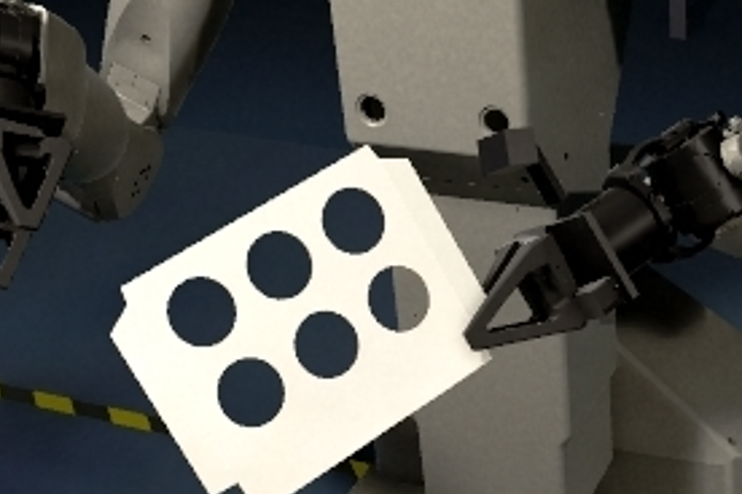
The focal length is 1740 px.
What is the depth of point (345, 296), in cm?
110.5
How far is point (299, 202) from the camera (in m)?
1.09
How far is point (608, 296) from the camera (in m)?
1.14
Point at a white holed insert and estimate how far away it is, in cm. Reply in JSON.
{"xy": [307, 438], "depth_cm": 108.7}
